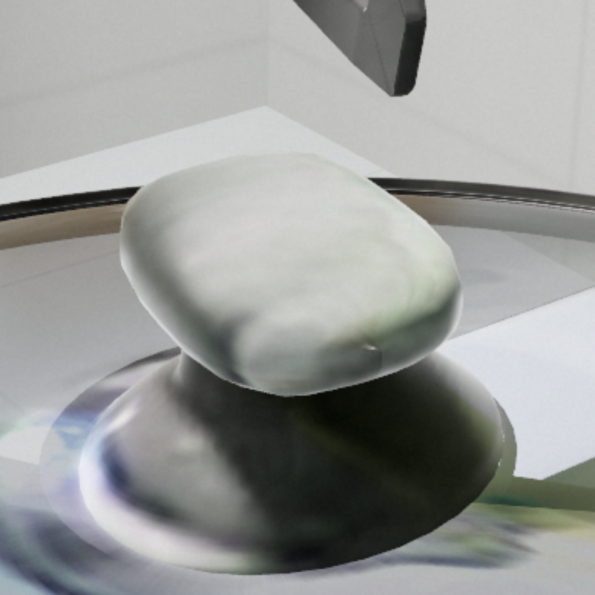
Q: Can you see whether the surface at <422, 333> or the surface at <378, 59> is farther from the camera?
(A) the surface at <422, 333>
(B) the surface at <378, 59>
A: B
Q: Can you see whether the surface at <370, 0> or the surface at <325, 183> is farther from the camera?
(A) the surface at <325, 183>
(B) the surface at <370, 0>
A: B
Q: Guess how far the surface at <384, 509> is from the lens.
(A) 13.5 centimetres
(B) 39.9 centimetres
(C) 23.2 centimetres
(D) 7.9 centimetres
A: C
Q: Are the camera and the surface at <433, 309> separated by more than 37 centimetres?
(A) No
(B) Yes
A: A
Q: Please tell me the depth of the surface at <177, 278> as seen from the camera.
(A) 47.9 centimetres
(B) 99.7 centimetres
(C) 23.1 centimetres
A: C
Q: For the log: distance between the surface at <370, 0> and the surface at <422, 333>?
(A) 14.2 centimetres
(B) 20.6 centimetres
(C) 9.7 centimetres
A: C
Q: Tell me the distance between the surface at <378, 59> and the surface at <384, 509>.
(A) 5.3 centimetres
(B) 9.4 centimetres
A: B
